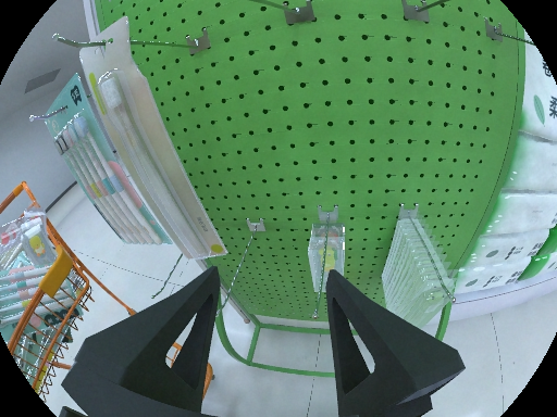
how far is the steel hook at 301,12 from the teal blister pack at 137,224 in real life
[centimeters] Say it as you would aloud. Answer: thirty-one centimetres
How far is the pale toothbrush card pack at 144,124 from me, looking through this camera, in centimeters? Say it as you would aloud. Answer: thirteen centimetres
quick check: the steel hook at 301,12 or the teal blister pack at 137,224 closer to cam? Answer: the steel hook
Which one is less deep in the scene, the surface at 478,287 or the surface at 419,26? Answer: the surface at 419,26
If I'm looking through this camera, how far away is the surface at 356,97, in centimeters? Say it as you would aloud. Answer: twenty centimetres
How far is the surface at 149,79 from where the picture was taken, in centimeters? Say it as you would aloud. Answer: twenty-two centimetres
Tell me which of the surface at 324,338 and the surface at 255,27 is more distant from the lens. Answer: the surface at 324,338
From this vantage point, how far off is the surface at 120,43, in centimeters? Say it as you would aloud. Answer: nine centimetres
